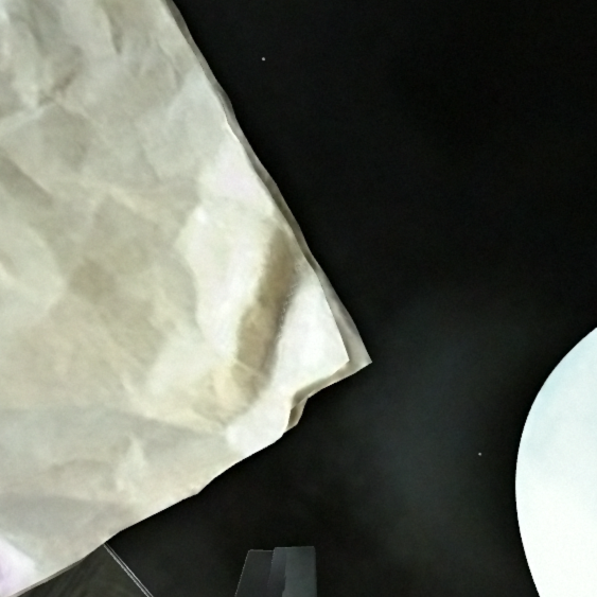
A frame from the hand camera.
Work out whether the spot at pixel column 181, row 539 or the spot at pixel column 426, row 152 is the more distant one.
The spot at pixel column 426, row 152.
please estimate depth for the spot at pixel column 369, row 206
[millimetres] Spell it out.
One hundred thirty millimetres.
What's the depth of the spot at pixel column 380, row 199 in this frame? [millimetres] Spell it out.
One hundred thirty-one millimetres.
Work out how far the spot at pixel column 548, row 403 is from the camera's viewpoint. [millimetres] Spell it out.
Ninety-five millimetres.
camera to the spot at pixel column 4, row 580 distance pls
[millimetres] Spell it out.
Ninety-four millimetres.
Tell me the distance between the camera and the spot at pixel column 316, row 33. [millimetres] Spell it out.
One hundred thirty-five millimetres.
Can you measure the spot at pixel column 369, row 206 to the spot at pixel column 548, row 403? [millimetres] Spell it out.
Seventy-five millimetres.
